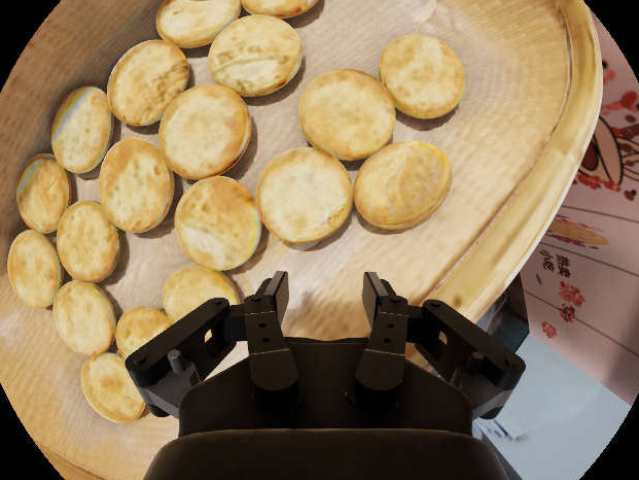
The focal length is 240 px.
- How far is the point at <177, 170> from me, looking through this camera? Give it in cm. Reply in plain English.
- Estimated at 19.6 centimeters.
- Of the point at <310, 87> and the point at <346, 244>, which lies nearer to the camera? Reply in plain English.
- Should be the point at <310, 87>.
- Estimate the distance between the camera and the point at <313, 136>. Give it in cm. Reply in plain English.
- Close to 21.6 centimeters.
